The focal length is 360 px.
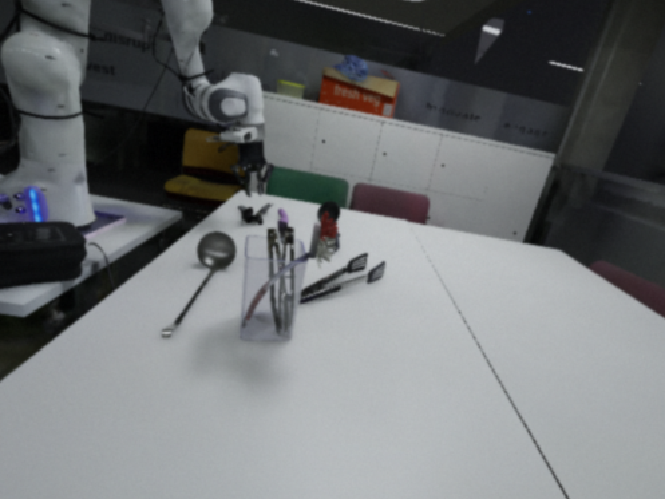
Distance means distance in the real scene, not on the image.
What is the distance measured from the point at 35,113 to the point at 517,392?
41.96 inches

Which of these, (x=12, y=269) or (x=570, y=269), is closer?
(x=12, y=269)

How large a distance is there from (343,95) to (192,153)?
3.725ft

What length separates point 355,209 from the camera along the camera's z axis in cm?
212.0

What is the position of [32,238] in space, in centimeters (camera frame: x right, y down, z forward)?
(-52.9, -2.0, 69.3)

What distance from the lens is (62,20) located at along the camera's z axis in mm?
754

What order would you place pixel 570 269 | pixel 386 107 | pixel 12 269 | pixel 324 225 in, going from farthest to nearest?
pixel 386 107 > pixel 570 269 > pixel 12 269 > pixel 324 225

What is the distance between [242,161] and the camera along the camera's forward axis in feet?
3.65

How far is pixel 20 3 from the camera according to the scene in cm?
71.6

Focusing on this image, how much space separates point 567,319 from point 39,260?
121.3cm

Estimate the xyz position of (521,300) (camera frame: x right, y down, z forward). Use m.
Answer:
(0.560, 0.149, 1.033)

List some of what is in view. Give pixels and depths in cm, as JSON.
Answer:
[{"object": "brush", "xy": [329, 234], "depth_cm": 59.1}, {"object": "silver metal ladle", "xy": [212, 254], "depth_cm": 92.0}, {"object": "black case", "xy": [23, 261], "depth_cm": 66.2}, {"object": "clear utensil holder", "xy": [252, 316], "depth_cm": 64.3}]

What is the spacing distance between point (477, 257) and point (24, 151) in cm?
131.4

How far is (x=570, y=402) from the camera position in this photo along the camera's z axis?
0.64m

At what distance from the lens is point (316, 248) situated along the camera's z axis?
2.006 feet

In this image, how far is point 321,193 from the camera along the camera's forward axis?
7.078ft

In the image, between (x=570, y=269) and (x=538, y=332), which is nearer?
(x=538, y=332)

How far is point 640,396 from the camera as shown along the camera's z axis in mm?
691
